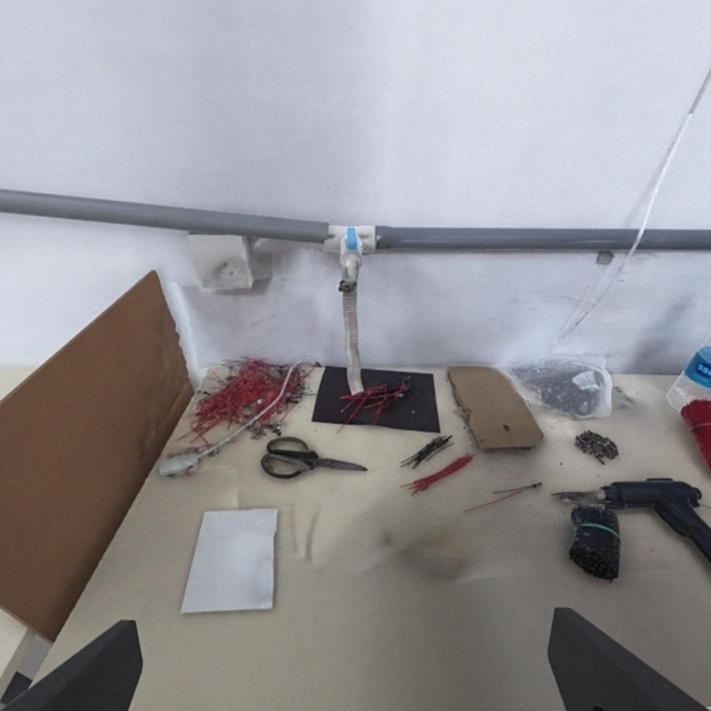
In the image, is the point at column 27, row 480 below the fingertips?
no
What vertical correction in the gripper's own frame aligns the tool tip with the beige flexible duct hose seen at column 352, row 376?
7.8 centimeters down
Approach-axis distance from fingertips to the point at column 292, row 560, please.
roughly 29.5 centimeters
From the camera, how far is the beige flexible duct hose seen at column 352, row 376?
roughly 51.3 centimeters
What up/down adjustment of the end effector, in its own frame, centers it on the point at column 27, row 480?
13.0 centimeters down
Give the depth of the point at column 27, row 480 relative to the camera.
roughly 36.4 centimeters
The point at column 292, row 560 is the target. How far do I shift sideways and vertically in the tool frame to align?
6.5 centimeters left, 25.9 centimeters down
